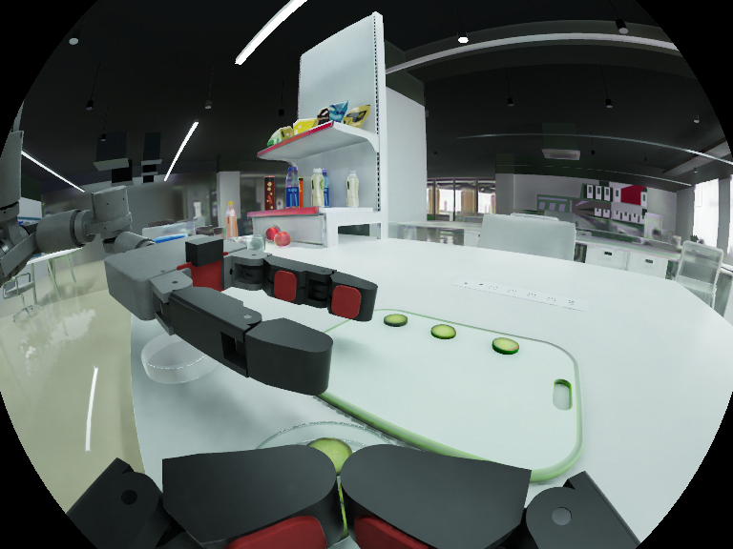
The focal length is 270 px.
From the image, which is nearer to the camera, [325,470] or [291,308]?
[325,470]

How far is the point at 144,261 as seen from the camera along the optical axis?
0.22 meters

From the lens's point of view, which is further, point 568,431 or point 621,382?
point 621,382

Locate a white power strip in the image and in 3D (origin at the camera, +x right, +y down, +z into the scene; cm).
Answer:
(510,293), at (28.2, 3.7, 46.8)

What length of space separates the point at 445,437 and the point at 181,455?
19.0 centimetres

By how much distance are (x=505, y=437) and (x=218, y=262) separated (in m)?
0.33

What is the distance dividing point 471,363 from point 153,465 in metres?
0.29

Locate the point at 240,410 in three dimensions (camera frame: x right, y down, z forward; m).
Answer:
(-0.106, 0.114, 0.185)

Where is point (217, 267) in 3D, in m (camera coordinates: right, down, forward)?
(-0.176, -0.008, 0.279)

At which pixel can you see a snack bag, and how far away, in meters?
(360,112), 1.110 meters

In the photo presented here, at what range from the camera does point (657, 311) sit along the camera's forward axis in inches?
11.97

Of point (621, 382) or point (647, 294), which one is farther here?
point (647, 294)

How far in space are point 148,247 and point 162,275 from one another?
114mm

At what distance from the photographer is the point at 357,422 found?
182 mm

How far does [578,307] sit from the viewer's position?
1.220 ft

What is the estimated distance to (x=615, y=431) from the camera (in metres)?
0.12

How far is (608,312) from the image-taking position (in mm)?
339

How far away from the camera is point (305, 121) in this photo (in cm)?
116.7

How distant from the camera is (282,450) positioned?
6.8 centimetres
